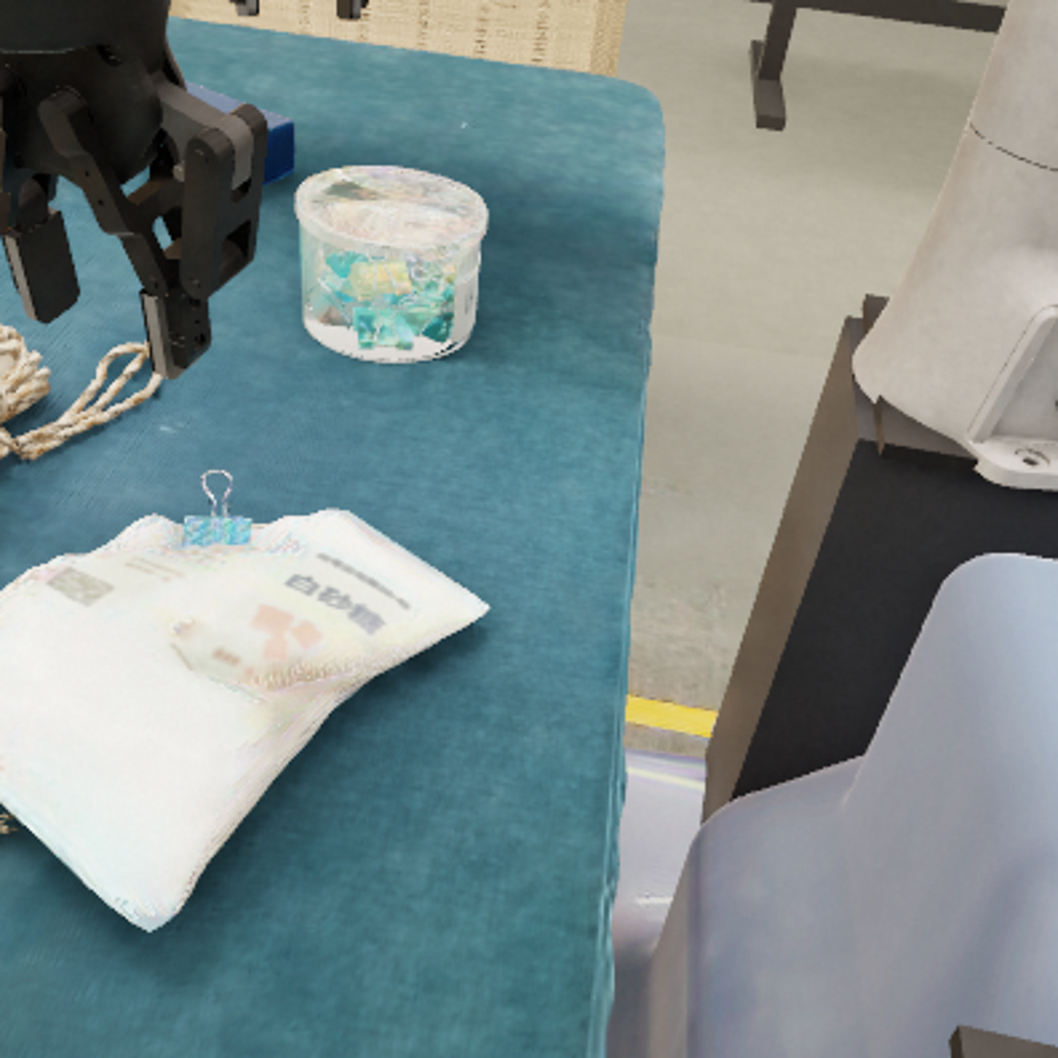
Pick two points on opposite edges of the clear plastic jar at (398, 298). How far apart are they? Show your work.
Real span: about 9.2 cm
Edges: (302, 288), (475, 306)
Apparent span = sqrt((475 - 302)^2 + (306 - 288)^2) = 174 px
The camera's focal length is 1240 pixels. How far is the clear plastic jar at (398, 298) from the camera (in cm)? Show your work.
Depth = focal length * real span / apparent span = 1240 * 9.2 / 174 = 65.6 cm
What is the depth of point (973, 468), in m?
0.624
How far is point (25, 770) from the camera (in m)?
0.397
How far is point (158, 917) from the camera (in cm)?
36.8
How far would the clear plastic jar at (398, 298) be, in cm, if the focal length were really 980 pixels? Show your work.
Depth = focal length * real span / apparent span = 980 * 9.2 / 174 = 51.8 cm
